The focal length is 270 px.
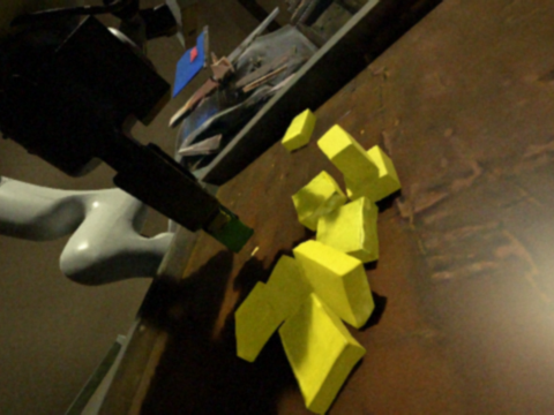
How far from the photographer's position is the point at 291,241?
26.6cm

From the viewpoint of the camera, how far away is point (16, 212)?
1.583 feet

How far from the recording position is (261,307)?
0.711 ft

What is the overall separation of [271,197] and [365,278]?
0.729ft

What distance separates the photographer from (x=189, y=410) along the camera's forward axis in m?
0.248

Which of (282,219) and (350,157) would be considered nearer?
(350,157)

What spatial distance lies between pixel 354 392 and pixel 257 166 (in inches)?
14.85

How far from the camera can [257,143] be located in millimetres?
475

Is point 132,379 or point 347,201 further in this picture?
point 132,379

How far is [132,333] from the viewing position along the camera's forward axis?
0.372 m

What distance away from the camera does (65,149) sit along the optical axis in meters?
0.162

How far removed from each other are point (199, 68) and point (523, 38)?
1231 millimetres

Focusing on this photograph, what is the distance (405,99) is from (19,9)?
0.271 m

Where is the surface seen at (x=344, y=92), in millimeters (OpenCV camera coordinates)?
(91, -156, 364)

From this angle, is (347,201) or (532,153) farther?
(347,201)

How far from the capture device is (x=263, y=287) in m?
0.235

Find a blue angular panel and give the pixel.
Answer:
(199, 61)

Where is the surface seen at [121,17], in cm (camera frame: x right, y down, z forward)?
(-8.9, -10.9, 15.2)
